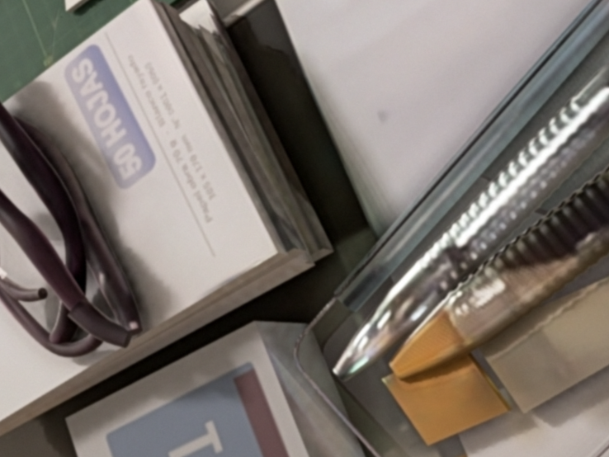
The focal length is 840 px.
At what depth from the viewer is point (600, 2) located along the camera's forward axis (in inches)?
10.00

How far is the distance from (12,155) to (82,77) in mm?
39

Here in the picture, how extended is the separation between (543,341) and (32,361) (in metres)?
0.18

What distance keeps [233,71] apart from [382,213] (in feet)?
0.27

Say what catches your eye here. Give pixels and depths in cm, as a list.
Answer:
- white notepad (239, 142): 28.5 cm
- shiny metallic cutter (582, 124): 25.4 cm

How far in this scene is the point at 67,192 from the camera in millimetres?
288

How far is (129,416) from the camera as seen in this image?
298mm

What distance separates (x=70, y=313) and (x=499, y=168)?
0.15m

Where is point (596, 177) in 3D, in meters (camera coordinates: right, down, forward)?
(0.088, -0.015, 0.253)

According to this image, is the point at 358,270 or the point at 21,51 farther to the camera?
the point at 21,51

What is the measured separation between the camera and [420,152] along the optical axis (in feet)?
0.95

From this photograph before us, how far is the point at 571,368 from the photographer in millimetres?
254

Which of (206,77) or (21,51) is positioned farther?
(21,51)

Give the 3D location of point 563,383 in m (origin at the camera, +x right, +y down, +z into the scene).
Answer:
(0.080, 0.048, 0.254)

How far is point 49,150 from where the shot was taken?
30.0cm

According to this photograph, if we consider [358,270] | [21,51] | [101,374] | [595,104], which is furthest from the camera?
[21,51]

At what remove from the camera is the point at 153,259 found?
0.28 m

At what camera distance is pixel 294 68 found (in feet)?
1.11
